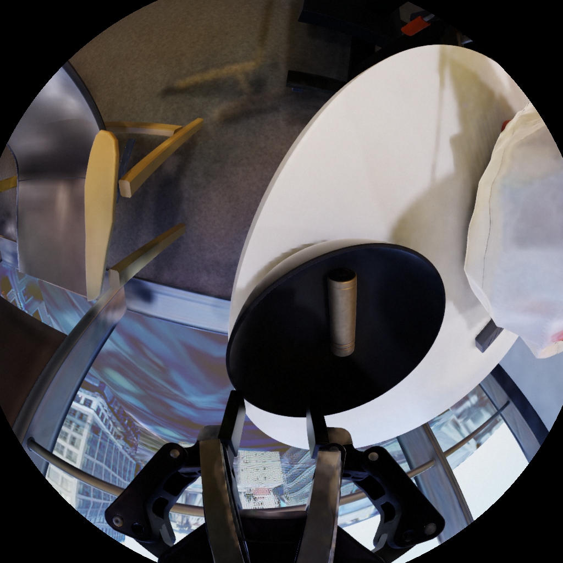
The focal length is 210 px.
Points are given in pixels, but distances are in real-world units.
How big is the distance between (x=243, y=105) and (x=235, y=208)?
44.7cm

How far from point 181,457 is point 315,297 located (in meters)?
0.15

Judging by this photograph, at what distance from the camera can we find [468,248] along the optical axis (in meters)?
0.17

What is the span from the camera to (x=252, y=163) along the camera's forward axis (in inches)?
29.75

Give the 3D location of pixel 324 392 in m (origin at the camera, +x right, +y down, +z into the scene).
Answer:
(0.044, 0.114, 0.194)

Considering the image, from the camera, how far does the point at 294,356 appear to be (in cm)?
20.7

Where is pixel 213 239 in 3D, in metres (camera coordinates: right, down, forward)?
(-0.299, -0.183, 0.890)

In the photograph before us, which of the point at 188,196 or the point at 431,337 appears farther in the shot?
the point at 188,196

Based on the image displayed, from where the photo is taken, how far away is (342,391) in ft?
0.63

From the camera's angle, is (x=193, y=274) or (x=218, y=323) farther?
(x=218, y=323)

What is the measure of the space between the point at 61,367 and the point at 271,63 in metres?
1.40

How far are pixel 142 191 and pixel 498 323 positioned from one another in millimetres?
1136

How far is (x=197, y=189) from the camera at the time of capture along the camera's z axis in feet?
2.54

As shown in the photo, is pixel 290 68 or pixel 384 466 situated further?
pixel 290 68

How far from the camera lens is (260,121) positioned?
26.54 inches

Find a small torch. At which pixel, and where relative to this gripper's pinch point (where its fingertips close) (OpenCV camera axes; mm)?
[345,304], offset (54, -56, 42)

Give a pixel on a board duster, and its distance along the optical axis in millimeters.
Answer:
(491, 331), 264 millimeters

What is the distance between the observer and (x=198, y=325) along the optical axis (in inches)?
42.30

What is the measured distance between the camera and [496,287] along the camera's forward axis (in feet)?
0.41
